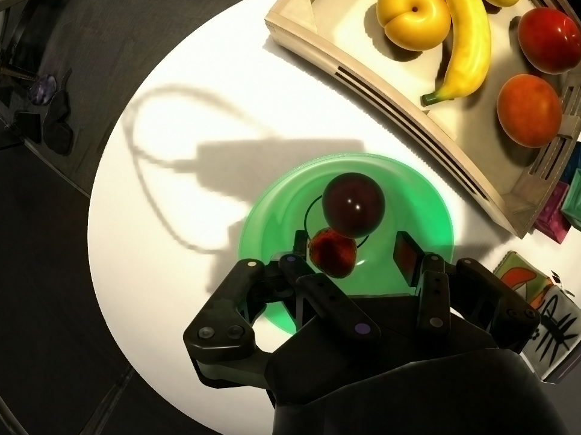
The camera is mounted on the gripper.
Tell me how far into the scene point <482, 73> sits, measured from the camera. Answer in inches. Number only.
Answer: 5.6
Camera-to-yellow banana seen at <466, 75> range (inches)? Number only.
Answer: 5.8
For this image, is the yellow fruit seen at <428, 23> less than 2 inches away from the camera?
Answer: No.
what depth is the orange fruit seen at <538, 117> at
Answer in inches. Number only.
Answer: 4.9
